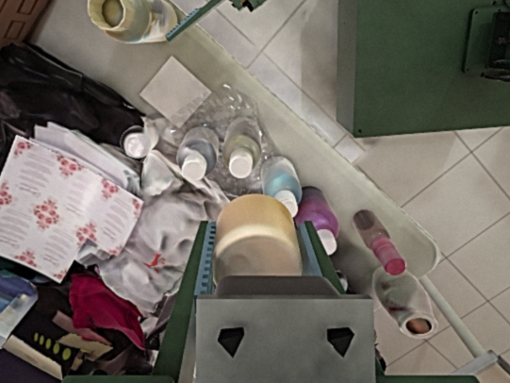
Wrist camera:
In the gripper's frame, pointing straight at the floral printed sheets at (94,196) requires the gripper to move down.
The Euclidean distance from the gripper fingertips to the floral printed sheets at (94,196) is 40.0 cm.
